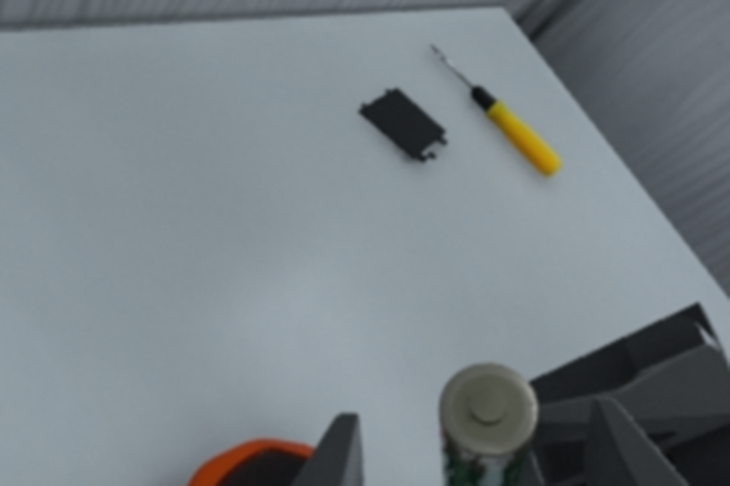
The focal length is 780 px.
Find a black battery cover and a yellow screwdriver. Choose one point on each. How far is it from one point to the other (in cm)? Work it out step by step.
Black battery cover: pixel (410, 120), depth ≈ 52.5 cm
Yellow screwdriver: pixel (492, 110), depth ≈ 60.0 cm
Difference across the image ≈ 6.4 cm
Depth difference = 60.0 − 52.5 = 7.5 cm
Distance = √(difference across the image² + depth difference²) = √(6.4² + 7.5²) = 9.9 cm
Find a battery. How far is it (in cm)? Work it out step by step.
Position in the image: (477, 445)
Edges: (440, 446), (530, 446)
Span in the image = 530 − 440 = 90 px
Actual span ≈ 1.3 cm
Depth = focal length × actual span / span in the image = 780 × 1.3 / 90 = 11.3 cm
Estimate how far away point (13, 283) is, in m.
0.29
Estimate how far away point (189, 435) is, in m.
0.30
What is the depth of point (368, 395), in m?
0.37
